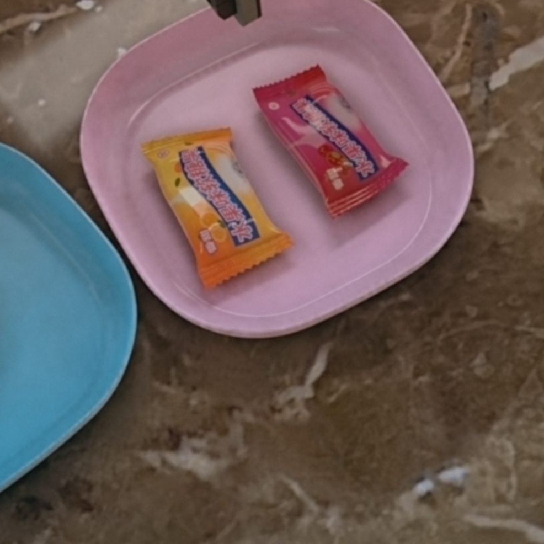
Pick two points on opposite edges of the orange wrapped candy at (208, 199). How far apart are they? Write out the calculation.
Real span ≈ 3.0 cm
Opposite edges: (176, 216), (247, 179)
Span in pixels = √((247 - 176)² + (216 - 179)²) = 80 px
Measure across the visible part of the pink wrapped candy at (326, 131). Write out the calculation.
Real span ≈ 3.0 cm
Opposite edges: (292, 155), (356, 112)
Span in pixels = √((356 - 292)² + (155 - 112)²) = 77 px
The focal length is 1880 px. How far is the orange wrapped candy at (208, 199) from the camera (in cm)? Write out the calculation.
Depth = focal length × real span / span in pixels = 1880 × 3.0 / 80 = 70.5 cm
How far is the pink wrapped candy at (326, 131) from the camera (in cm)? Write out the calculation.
Depth = focal length × real span / span in pixels = 1880 × 3.0 / 77 = 73.2 cm
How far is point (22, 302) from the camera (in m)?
0.693
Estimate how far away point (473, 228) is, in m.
0.698
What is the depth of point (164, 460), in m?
0.666
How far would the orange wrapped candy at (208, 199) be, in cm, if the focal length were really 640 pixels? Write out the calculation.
Depth = focal length × real span / span in pixels = 640 × 3.0 / 80 = 24.0 cm
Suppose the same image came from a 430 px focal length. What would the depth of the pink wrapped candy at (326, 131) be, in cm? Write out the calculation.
Depth = focal length × real span / span in pixels = 430 × 3.0 / 77 = 16.8 cm
